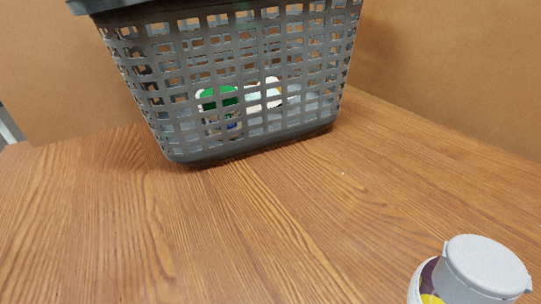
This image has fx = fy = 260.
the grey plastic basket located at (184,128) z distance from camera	53 cm
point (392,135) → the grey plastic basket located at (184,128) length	42 cm
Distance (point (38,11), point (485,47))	79 cm
